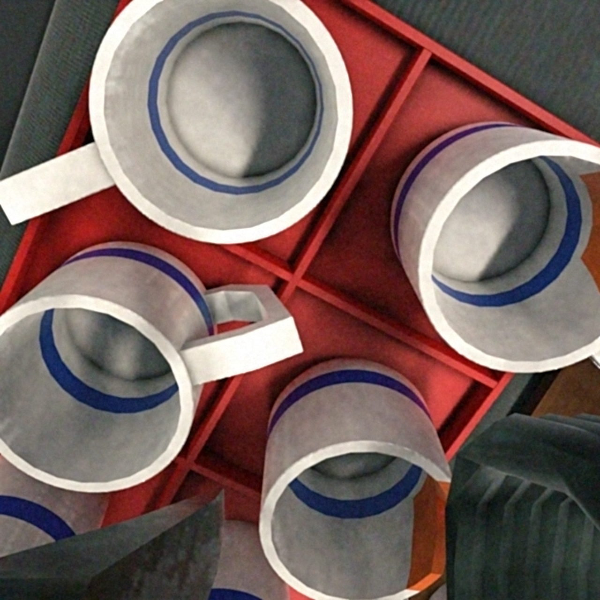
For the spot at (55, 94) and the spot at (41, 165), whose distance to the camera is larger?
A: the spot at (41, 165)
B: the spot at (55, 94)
B

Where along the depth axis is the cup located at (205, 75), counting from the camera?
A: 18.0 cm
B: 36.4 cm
A

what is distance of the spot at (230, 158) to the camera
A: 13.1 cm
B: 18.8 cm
B

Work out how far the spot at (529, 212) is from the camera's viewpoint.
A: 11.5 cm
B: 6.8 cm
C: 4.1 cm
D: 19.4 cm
D

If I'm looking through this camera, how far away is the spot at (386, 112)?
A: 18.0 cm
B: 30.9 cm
A

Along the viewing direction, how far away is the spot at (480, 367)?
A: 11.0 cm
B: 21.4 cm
B

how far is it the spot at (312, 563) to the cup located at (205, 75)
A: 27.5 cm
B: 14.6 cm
B

